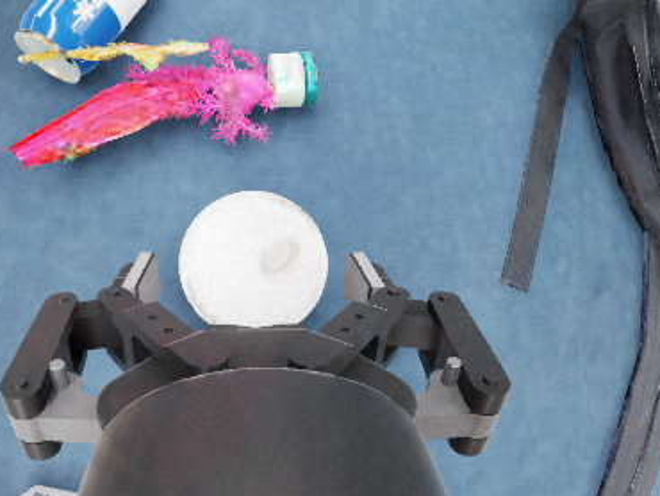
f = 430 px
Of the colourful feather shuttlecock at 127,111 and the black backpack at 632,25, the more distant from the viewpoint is the black backpack.
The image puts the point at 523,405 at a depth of 28.7 cm.
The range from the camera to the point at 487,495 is 27.1 cm.
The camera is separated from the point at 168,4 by 28.2 cm.
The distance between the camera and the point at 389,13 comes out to 31.9 cm.
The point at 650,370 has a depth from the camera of 30.9 cm.
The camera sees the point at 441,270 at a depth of 28.9 cm.
